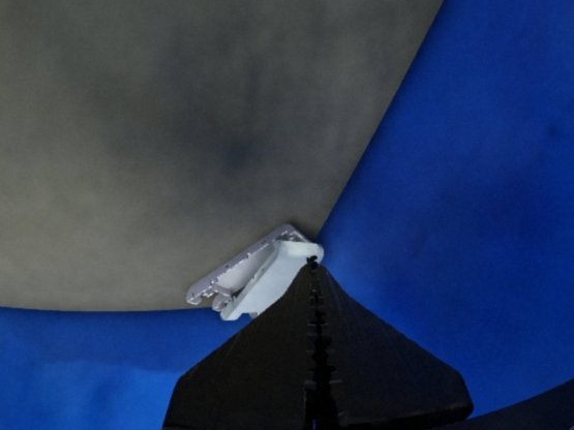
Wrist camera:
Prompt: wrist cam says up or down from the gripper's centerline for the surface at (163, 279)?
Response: down

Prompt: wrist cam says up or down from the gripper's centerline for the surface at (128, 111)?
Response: up

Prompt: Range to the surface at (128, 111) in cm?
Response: 10.5

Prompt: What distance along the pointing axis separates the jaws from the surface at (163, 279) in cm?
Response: 6.3

